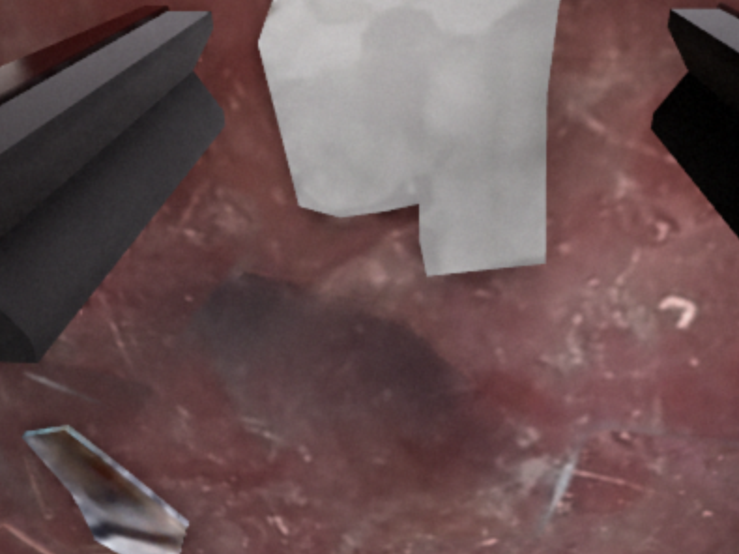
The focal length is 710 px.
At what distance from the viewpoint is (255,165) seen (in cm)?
15.2

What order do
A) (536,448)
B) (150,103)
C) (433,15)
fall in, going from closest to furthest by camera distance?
(150,103) → (433,15) → (536,448)

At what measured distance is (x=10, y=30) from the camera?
140mm

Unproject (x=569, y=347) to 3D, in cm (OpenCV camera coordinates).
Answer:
(4.8, 1.7, 17.0)

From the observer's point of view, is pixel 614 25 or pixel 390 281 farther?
pixel 390 281

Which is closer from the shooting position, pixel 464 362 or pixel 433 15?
pixel 433 15

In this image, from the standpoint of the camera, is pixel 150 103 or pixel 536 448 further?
pixel 536 448

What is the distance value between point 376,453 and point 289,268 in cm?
6.0

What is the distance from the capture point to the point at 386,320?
0.558 ft

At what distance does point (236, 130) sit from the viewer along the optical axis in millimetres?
148

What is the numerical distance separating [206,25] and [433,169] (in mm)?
56

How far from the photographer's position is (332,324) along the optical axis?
17.2 centimetres

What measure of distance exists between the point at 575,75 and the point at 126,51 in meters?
0.087

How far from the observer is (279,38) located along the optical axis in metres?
0.135

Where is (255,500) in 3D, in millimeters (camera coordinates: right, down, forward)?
(-32, 62, 205)

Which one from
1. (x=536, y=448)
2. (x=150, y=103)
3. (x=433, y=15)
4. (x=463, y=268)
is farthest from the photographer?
(x=536, y=448)

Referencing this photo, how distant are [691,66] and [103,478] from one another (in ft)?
0.582

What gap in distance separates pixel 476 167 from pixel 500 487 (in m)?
0.095

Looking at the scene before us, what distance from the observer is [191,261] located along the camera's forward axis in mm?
165

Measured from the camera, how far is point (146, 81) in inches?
3.56

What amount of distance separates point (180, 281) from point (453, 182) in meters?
0.069

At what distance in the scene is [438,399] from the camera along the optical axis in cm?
18.2

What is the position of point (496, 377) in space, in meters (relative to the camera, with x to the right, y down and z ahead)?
(0.032, 0.024, 0.177)
